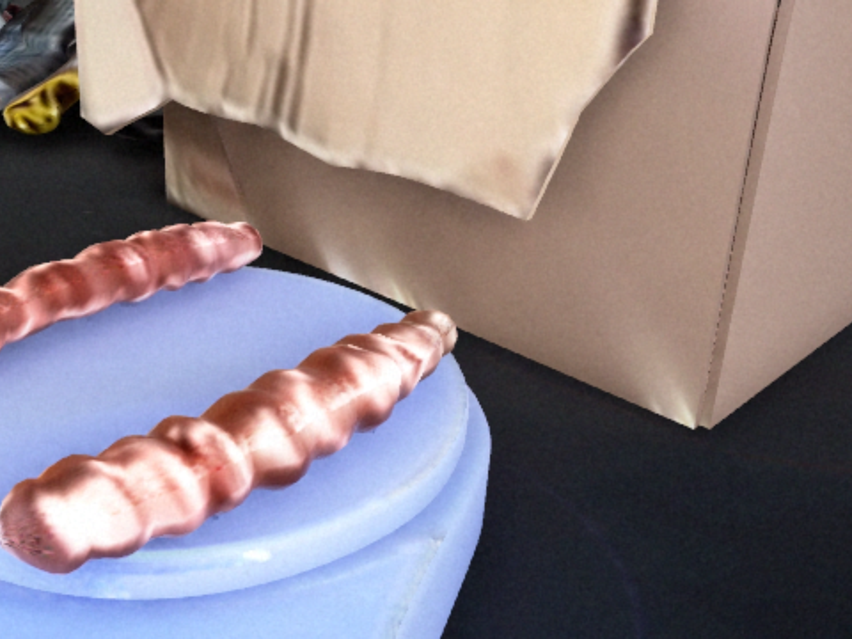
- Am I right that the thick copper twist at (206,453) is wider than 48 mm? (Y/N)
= N
